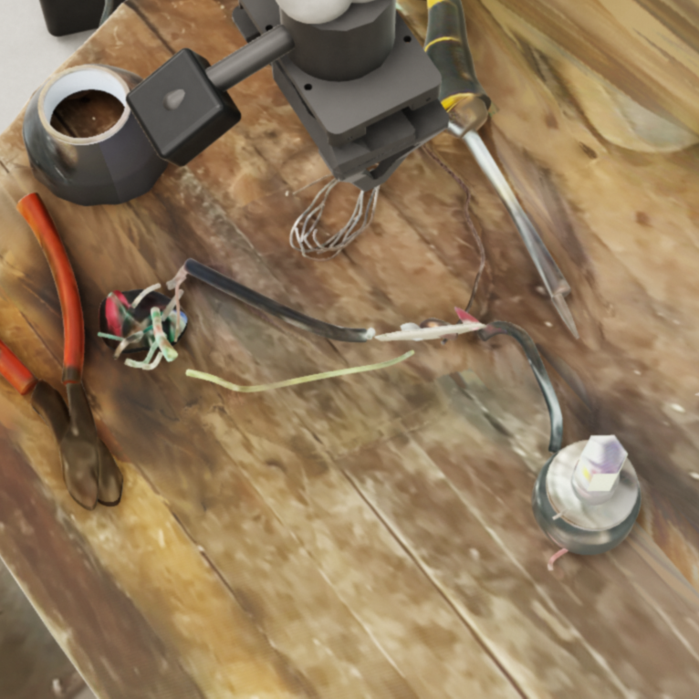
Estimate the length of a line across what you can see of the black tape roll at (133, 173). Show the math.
Actual size ≈ 8.2 cm
Opposite edges: (79, 205), (115, 66)
Apparent size = sqrt((115 - 79)^2 + (205 - 66)^2) = 144 px
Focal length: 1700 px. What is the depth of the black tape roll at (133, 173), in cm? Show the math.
Depth = focal length * actual size / apparent size = 1700 * 8.2 / 144 = 96.8 cm
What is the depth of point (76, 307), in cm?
93.5
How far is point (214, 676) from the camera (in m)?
0.863
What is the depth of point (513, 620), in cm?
88.4
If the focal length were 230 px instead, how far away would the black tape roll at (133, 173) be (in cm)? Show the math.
Depth = focal length * actual size / apparent size = 230 * 8.2 / 144 = 13.1 cm
